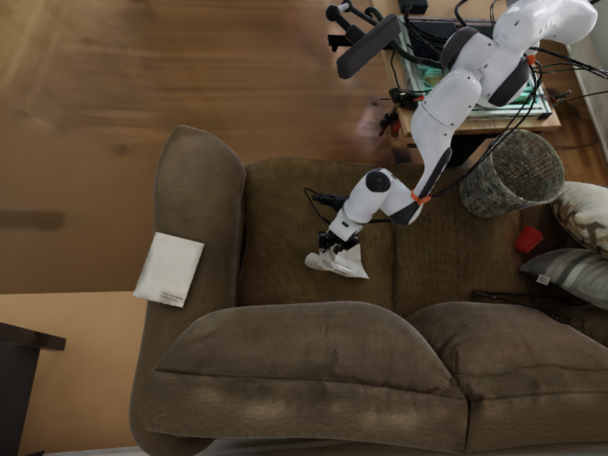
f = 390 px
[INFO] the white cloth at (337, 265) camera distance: 129 cm
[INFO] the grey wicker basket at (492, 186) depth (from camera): 128 cm
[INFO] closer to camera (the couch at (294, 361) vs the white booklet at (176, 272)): The couch
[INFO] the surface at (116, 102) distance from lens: 207 cm
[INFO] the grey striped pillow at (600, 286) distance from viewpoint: 122 cm
